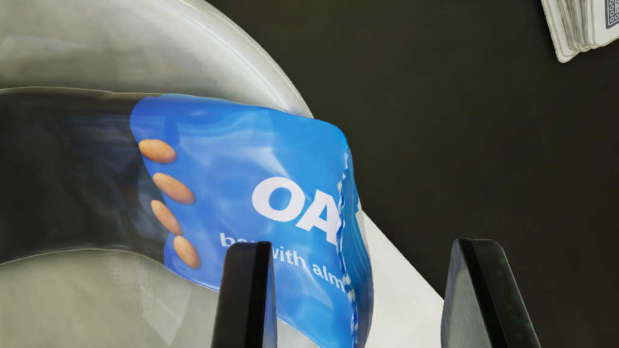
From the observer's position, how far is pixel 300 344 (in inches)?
5.06

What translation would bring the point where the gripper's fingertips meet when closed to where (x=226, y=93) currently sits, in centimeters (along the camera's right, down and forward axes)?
(-2.3, -3.2, 2.0)

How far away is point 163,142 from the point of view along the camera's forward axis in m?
0.12

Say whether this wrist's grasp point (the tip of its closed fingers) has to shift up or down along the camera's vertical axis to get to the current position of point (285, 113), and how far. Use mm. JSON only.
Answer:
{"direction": "up", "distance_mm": 26}

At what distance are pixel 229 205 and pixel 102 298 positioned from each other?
53 millimetres

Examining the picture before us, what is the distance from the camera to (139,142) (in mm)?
122

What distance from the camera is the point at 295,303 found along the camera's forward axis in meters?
0.12

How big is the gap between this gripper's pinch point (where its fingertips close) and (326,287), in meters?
0.02

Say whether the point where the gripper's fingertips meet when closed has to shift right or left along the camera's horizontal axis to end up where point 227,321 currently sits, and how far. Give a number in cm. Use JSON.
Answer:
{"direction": "left", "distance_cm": 1.8}

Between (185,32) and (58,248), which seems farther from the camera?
(58,248)

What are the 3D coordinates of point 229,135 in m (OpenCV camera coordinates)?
(-0.013, -0.006, 0.110)

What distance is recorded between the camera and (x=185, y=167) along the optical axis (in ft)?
0.39

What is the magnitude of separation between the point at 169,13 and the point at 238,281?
0.04 m

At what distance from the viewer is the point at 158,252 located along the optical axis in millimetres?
136

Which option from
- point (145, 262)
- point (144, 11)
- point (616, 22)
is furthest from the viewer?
point (616, 22)

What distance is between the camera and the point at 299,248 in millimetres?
118

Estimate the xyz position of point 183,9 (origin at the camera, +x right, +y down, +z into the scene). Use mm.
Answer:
(-16, -21, 87)

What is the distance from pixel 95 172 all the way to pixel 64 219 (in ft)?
0.05

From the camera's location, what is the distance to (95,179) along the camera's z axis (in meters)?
0.13

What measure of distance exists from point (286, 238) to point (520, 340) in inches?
1.96

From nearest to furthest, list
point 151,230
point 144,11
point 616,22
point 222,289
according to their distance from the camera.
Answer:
point 222,289 → point 144,11 → point 151,230 → point 616,22

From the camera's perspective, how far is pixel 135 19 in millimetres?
115

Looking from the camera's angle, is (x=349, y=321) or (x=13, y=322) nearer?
(x=349, y=321)

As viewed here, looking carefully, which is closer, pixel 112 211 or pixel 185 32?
pixel 185 32

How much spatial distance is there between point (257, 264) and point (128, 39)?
0.181ft

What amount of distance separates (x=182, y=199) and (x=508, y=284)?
0.06m

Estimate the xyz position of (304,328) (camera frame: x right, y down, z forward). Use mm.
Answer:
(-1, 29, 126)
